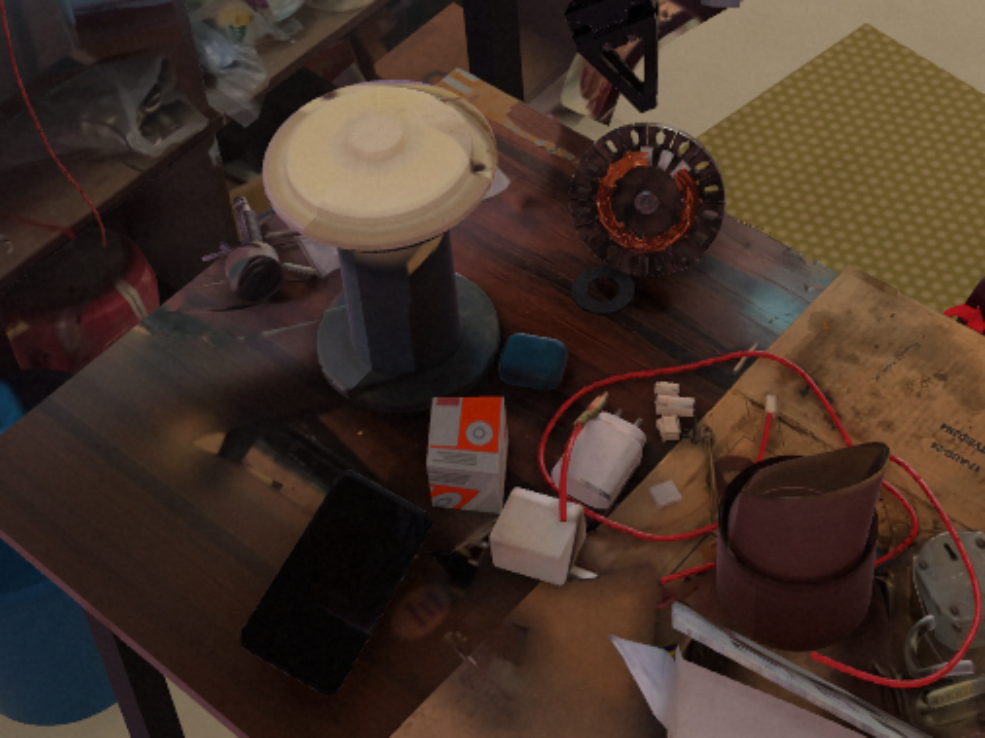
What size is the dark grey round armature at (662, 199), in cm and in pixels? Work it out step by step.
True size ~ 12.8 cm
Endpoints: (570, 199), (725, 199)
Apparent size = 725 - 570 = 155 px
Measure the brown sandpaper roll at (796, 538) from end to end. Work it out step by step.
True size ~ 13.5 cm
Endpoints: (782, 650), (807, 456)
Apparent size = sqrt((807 - 782)**2 + (650 - 456)**2) = 196 px
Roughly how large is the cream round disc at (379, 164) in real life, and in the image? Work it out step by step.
True size ~ 17.5 cm
Endpoints: (263, 179), (496, 150)
Apparent size = sqrt((496 - 263)**2 + (179 - 150)**2) = 235 px
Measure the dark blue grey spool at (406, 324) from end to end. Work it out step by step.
True size ~ 14.8 cm
Endpoints: (315, 339), (496, 310)
Apparent size = sqrt((496 - 315)**2 + (339 - 310)**2) = 183 px
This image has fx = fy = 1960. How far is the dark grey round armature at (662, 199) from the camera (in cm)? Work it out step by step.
Distance from the camera = focal length * true size / apparent size = 1960 * 12.8 / 155 = 161.9 cm
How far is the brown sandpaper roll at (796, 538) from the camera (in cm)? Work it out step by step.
Distance from the camera = focal length * true size / apparent size = 1960 * 13.5 / 196 = 135.0 cm
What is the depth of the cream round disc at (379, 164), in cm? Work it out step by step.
Distance from the camera = focal length * true size / apparent size = 1960 * 17.5 / 235 = 146.0 cm
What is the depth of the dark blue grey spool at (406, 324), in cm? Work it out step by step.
Distance from the camera = focal length * true size / apparent size = 1960 * 14.8 / 183 = 158.5 cm
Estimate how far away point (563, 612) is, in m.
1.40
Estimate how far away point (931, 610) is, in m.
1.35
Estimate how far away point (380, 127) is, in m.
1.46
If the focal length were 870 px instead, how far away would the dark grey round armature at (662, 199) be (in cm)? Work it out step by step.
Distance from the camera = focal length * true size / apparent size = 870 * 12.8 / 155 = 71.8 cm
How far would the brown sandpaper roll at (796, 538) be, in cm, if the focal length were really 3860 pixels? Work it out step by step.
Distance from the camera = focal length * true size / apparent size = 3860 * 13.5 / 196 = 265.9 cm
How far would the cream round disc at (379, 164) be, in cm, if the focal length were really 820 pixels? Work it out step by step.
Distance from the camera = focal length * true size / apparent size = 820 * 17.5 / 235 = 61.1 cm
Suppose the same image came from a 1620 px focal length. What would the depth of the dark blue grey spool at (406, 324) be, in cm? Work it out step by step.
Distance from the camera = focal length * true size / apparent size = 1620 * 14.8 / 183 = 131.0 cm
